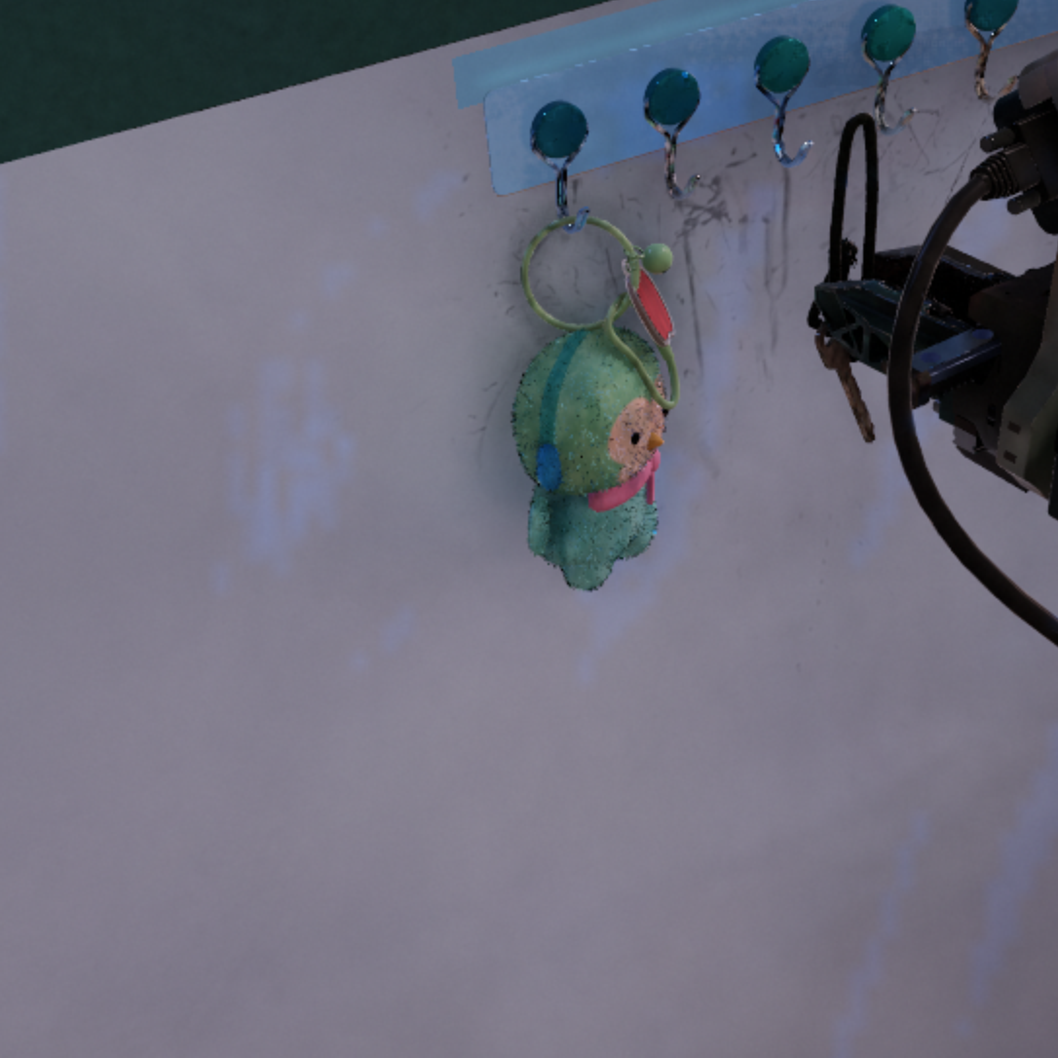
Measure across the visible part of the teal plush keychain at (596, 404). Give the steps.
Real size ≈ 5.9 cm
Edges: (516, 399), (671, 409)
Size in the image = √((671 − 516)² + (409 − 399)²) = 155 px
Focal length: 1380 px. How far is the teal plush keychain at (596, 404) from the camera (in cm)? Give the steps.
Depth = focal length × real size ÷ size in the image = 1380 × 5.9 ÷ 155 = 52.5 cm
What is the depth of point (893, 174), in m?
0.545
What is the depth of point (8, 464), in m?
0.497
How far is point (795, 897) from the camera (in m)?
0.783
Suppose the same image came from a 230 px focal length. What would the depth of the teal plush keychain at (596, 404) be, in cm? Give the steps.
Depth = focal length × real size ÷ size in the image = 230 × 5.9 ÷ 155 = 8.8 cm
